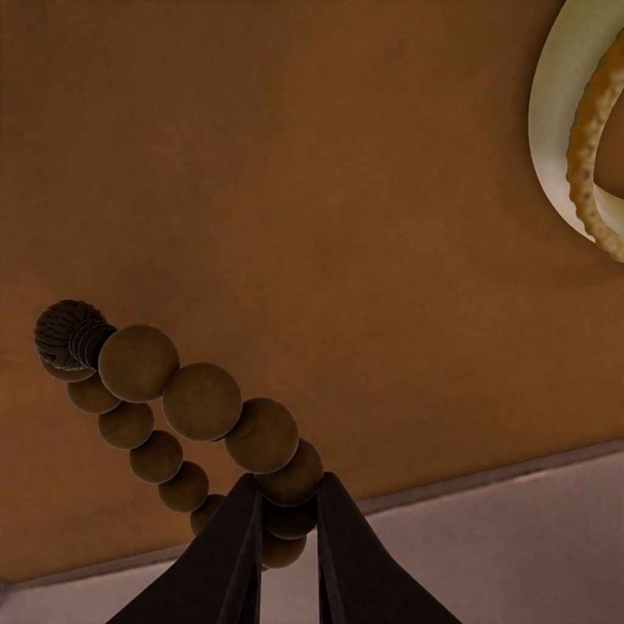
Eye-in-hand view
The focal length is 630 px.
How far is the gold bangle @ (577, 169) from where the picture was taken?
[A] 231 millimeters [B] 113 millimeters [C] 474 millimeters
B
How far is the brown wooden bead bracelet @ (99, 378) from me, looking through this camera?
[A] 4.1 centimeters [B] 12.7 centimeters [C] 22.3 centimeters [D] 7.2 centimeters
B
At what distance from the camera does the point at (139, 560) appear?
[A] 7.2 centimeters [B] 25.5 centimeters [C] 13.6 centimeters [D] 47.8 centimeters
B
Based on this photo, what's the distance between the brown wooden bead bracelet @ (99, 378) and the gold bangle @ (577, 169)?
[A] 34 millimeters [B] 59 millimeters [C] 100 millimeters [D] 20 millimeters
C
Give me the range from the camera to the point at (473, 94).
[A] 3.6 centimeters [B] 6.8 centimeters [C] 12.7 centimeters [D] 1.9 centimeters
C
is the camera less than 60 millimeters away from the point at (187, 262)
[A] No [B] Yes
A
